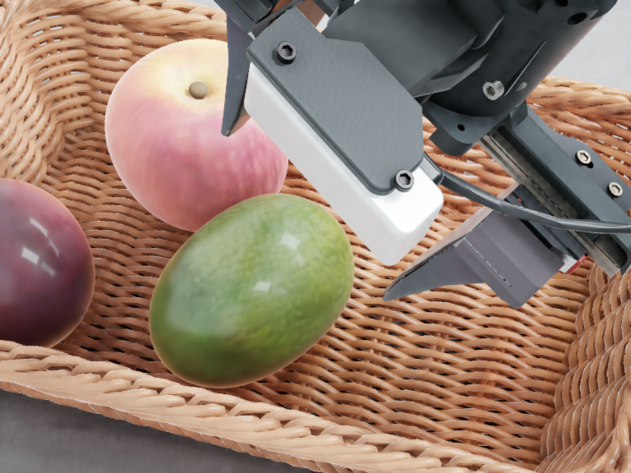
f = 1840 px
I'd like the distance from the camera to the spot at pixel x=203, y=121.
=> Approx. 67.8 centimeters.
what is distance of the spot at pixel x=357, y=365 to the camera
=> Approx. 68.6 centimeters.
how far is it the green fruit @ x=267, y=243 to the spot at pixel x=414, y=103
=> Approx. 18.1 centimeters.
For this image, determine the depth of the green fruit @ x=267, y=243.
=> Approx. 65.4 centimeters.
The spot at pixel x=311, y=405 — depth?
=> Approx. 67.3 centimeters.
